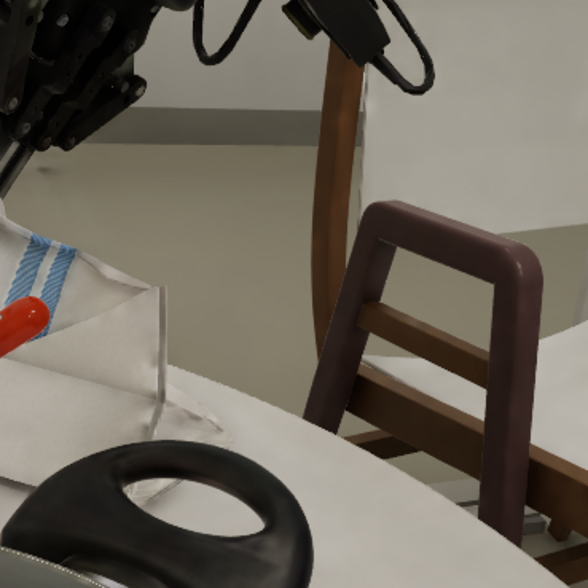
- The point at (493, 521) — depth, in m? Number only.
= 1.26
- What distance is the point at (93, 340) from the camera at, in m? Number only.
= 0.60
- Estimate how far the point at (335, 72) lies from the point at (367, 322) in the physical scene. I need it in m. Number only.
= 0.27
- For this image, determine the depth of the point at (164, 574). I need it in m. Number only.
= 0.35
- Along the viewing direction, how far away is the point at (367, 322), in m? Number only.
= 1.41
